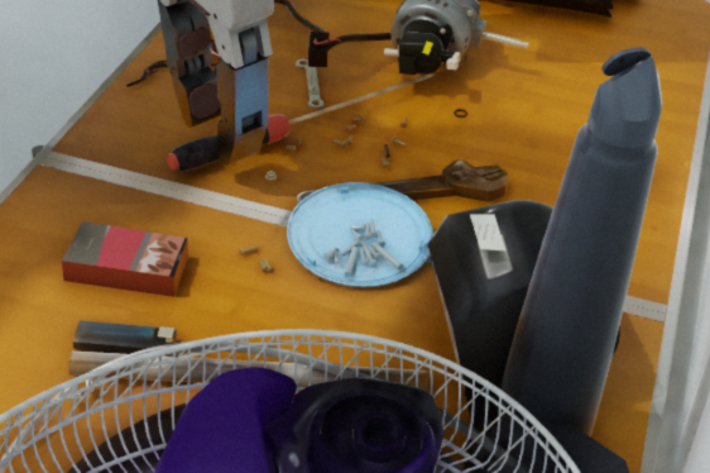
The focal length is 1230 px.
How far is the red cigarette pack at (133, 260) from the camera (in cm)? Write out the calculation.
Physical size ≈ 9.7 cm
Endpoints: (66, 250), (184, 268)
Apparent size = √((184 - 66)² + (268 - 250)²) = 119 px
Depth = focal length × physical size / apparent size = 1230 × 9.7 / 119 = 100.3 cm
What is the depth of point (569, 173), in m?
0.738
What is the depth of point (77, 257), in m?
1.009
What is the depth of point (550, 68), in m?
1.324
